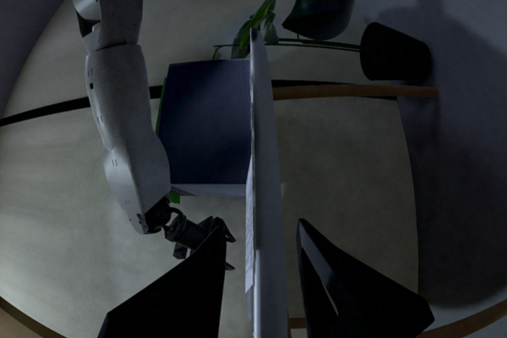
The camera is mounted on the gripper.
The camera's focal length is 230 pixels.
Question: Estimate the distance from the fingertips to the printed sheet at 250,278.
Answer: 20.0 centimetres

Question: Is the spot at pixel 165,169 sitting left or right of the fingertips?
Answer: left

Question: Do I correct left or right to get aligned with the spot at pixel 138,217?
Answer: left

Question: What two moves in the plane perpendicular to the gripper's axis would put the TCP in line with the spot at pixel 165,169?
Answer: 16.1 centimetres left, then 10.9 centimetres down

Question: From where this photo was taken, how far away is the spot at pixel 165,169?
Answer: 39.6 centimetres

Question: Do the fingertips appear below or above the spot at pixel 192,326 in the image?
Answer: above

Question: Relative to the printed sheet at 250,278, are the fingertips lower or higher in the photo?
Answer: higher

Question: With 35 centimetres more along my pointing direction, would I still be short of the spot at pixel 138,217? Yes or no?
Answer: no

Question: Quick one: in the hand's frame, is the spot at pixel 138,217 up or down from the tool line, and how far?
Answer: 17.3 centimetres down

